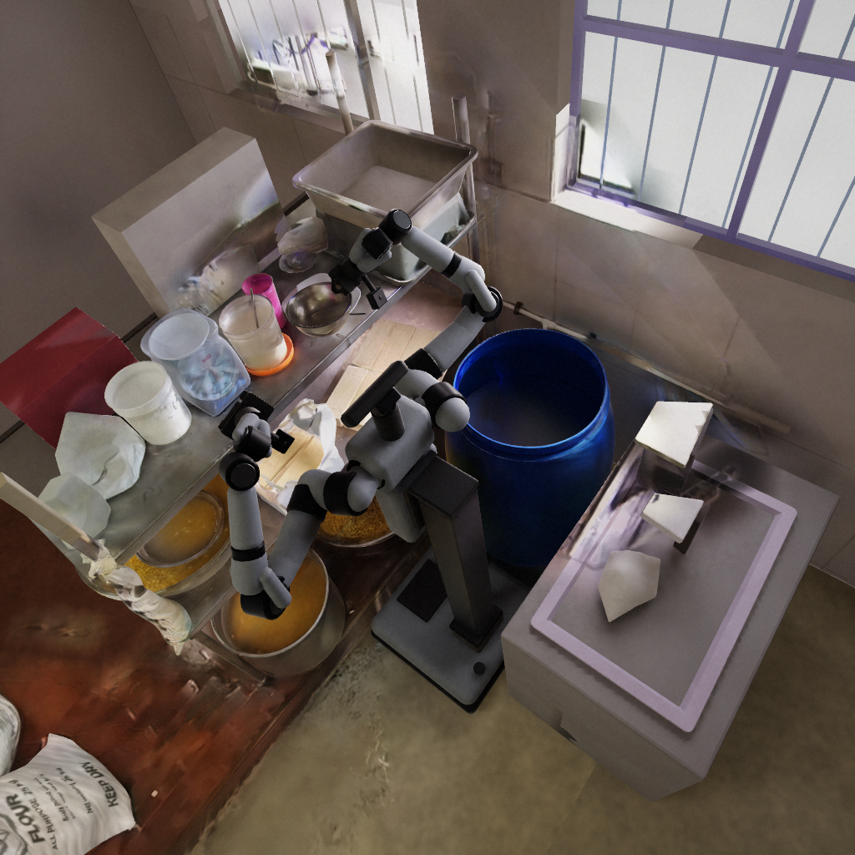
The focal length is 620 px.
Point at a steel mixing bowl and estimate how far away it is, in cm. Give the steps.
Location: (318, 321)
Endpoints: (294, 294), (346, 323)
Span in pixels = sqrt((346 - 294)^2 + (323 - 294)^2) = 60 px
True span: about 14.9 cm
Distance = focal length * true span / span in pixels = 620 * 14.9 / 60 = 154.0 cm
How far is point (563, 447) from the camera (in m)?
1.81
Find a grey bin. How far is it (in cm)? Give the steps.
Location: (377, 169)
Endpoints: (314, 159), (454, 196)
Span in pixels = sqrt((454 - 314)^2 + (196 - 159)^2) = 145 px
True span: about 41.6 cm
Distance = focal length * true span / span in pixels = 620 * 41.6 / 145 = 177.9 cm
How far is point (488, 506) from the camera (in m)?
2.05
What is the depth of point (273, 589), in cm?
121.6
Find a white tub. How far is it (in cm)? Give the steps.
Location: (159, 417)
Endpoints: (120, 370), (184, 434)
Span in pixels = sqrt((184 - 120)^2 + (434 - 370)^2) = 91 px
True span: about 21.0 cm
Distance = focal length * true span / span in pixels = 620 * 21.0 / 91 = 143.1 cm
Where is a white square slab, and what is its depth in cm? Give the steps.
Location: (686, 423)
Endpoints: (650, 412), (698, 436)
Span in pixels = sqrt((698 - 650)^2 + (436 - 412)^2) = 54 px
True span: about 13.3 cm
Distance = focal length * true span / span in pixels = 620 * 13.3 / 54 = 152.7 cm
